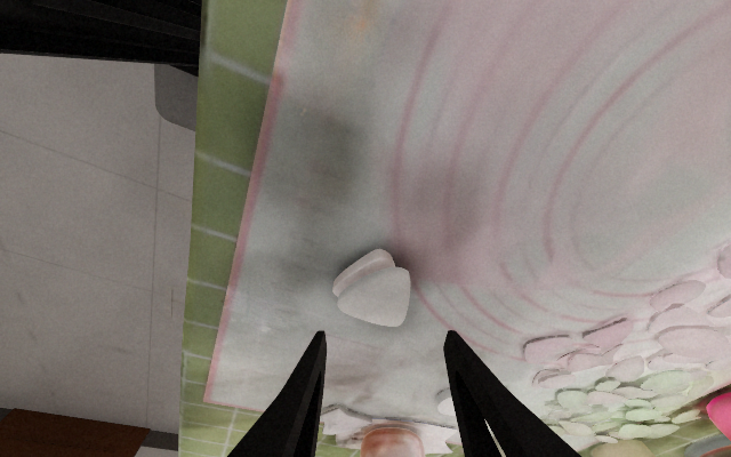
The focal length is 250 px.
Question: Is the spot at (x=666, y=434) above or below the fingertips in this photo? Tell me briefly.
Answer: In the photo, the spot at (x=666, y=434) is below the fingertips.

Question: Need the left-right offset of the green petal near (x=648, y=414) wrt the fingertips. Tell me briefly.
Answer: 9.7 in to the right.

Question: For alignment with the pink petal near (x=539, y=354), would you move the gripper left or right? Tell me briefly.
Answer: That's right.

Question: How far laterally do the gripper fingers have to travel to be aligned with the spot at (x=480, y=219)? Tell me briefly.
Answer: My estimate is 1.9 in to the right.

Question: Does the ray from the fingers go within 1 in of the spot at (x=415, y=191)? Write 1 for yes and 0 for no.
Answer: 0

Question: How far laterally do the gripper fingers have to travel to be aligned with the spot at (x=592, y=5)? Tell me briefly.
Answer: Probably 2.7 in to the right.

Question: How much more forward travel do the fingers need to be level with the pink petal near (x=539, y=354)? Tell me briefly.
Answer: 1.5 in.

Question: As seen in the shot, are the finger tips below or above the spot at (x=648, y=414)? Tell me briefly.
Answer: The finger tips appear above the spot at (x=648, y=414) in the shot.

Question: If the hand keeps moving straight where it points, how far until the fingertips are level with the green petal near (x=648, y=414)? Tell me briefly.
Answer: The green petal near (x=648, y=414) is 1.3 in ahead.

